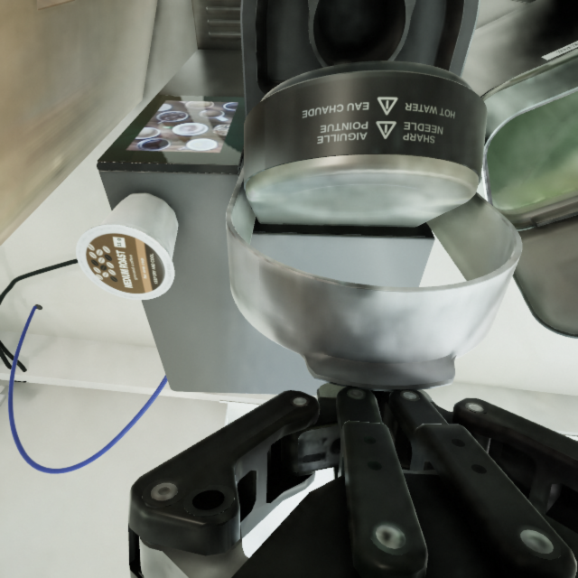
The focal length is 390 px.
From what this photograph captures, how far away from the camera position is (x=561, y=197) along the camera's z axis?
0.36m

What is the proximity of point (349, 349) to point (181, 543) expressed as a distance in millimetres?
73

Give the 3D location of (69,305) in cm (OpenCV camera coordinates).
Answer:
(-42.9, 3.3, 75.4)

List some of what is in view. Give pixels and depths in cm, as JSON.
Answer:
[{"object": "white coffee pod", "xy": [145, 232], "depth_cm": 19.3}]

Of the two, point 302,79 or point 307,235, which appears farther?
point 307,235

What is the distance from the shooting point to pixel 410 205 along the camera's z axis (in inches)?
7.58

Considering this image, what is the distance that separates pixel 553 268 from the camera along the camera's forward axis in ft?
1.10

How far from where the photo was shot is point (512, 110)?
29.4 centimetres

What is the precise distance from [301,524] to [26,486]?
751 millimetres

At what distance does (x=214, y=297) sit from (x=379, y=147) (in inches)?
7.14

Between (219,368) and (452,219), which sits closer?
(452,219)

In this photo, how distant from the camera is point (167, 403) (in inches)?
30.40

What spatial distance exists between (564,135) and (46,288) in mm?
826

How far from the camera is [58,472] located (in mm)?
474

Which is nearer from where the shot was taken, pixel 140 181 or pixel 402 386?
pixel 402 386

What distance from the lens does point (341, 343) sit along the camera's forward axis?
12.7cm

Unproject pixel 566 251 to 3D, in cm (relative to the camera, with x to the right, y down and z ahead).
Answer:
(24.4, -3.3, 33.8)

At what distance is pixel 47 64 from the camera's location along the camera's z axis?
244mm
